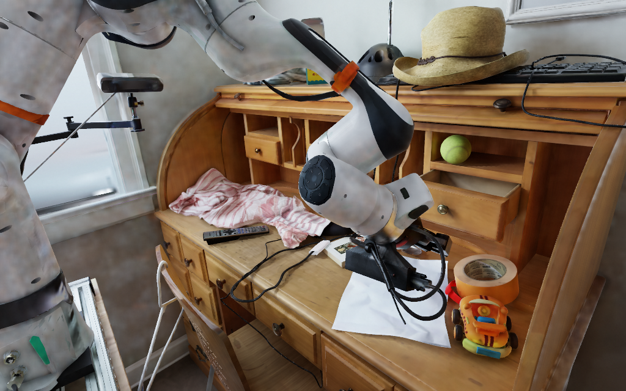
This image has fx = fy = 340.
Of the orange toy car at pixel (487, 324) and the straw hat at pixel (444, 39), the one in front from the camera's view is the orange toy car.
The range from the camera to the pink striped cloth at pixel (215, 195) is 1291 millimeters.
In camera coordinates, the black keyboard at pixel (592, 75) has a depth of 548 millimeters.
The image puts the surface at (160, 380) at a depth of 1450 millimeters.
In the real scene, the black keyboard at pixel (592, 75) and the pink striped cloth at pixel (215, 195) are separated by 1118 millimeters, point to point.
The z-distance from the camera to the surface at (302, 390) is 961 millimeters.
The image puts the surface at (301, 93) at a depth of 999 millimeters.
